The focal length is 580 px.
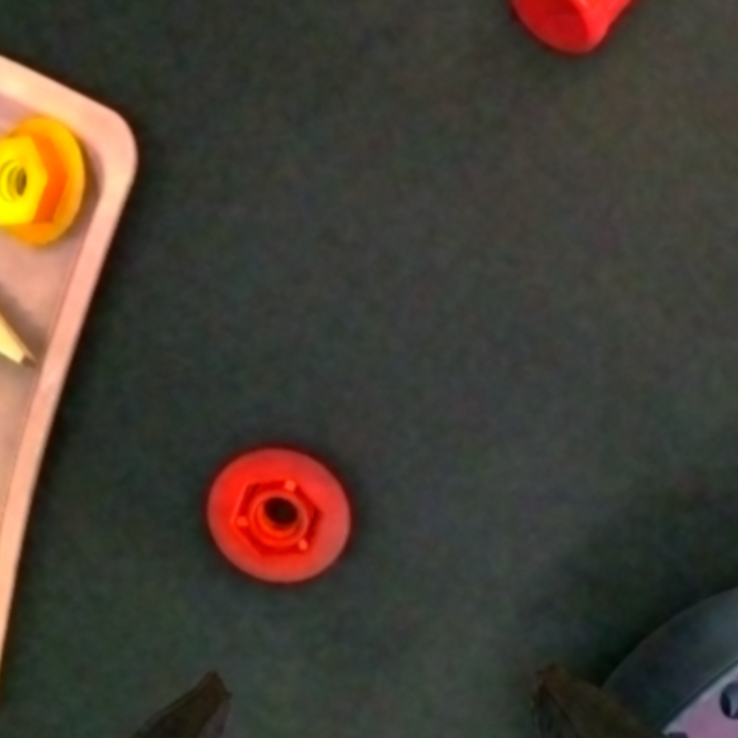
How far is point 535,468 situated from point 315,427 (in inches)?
2.43

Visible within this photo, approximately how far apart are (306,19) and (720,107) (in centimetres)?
13.4

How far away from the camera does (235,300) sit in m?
0.152

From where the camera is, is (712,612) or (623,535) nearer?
(712,612)

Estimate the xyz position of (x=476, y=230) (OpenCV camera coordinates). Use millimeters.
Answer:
(29, -37, 151)

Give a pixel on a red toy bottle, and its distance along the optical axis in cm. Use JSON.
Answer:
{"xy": [580, 15], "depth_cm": 12.1}

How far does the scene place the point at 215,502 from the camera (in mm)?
143

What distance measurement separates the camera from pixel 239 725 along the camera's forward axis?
0.534 feet

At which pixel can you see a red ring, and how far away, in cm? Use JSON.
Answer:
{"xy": [254, 537], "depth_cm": 14.8}

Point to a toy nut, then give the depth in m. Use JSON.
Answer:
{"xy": [54, 202], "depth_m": 0.137}

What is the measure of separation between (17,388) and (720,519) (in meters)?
0.219

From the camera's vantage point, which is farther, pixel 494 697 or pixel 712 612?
pixel 494 697

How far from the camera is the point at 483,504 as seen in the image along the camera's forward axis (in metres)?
0.157

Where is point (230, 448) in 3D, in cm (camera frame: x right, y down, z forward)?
(-3.8, 2.2, 15.5)

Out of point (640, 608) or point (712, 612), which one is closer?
point (712, 612)

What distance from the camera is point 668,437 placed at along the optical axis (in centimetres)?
15.6

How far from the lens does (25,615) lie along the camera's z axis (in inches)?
6.29

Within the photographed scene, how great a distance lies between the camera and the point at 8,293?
0.489ft

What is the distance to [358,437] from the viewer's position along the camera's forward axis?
0.155 m

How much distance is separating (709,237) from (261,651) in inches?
7.20
